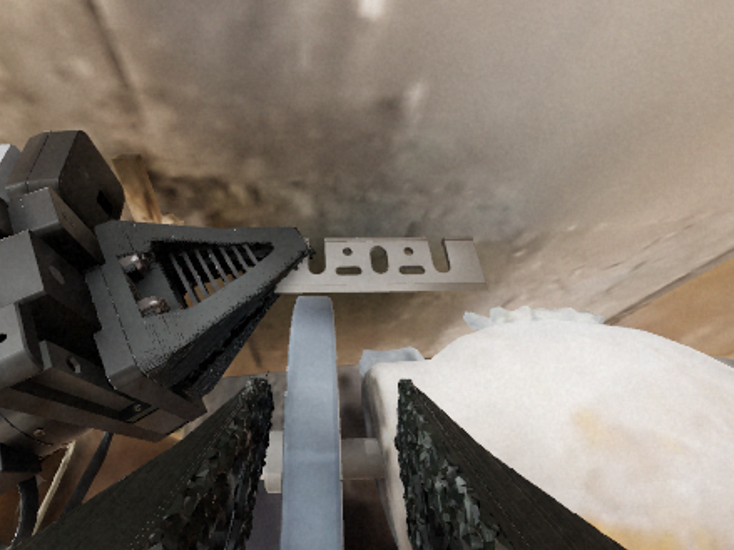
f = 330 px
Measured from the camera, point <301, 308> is 12 centimeters away.
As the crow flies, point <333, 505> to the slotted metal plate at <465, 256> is 12 centimeters.
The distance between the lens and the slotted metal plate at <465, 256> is 16 centimeters.
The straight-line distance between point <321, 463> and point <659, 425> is 10 centimeters.
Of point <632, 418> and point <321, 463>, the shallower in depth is point <321, 463>.
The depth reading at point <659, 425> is 11 centimeters.
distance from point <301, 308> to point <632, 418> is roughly 11 centimeters
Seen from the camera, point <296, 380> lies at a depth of 9 centimeters.
